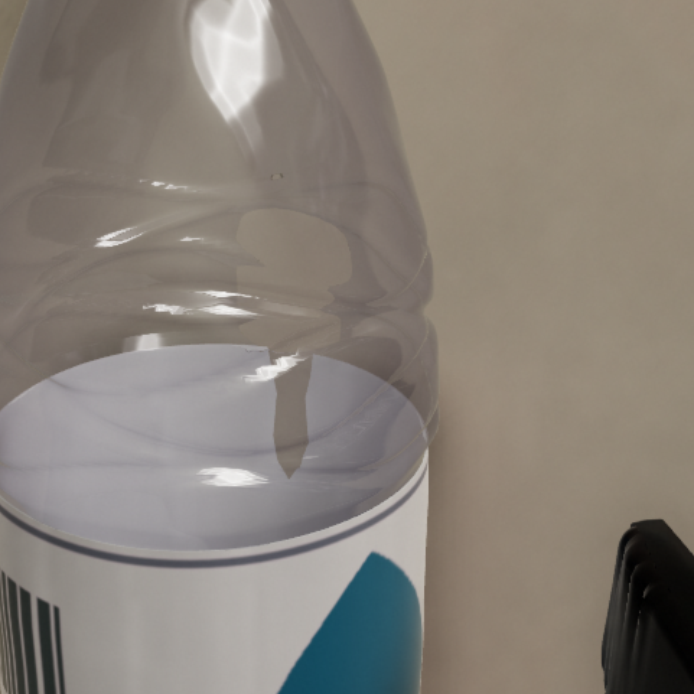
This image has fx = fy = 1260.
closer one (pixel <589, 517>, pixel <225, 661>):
Pixel <225, 661>
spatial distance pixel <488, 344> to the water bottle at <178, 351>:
6.5 centimeters
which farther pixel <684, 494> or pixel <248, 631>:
Pixel <684, 494>
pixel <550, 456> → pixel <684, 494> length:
2.0 centimeters
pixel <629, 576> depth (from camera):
13.8 centimeters
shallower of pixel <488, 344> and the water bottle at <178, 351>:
The water bottle at <178, 351>
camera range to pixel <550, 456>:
19.2 centimeters
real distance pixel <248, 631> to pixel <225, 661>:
0.5 centimeters
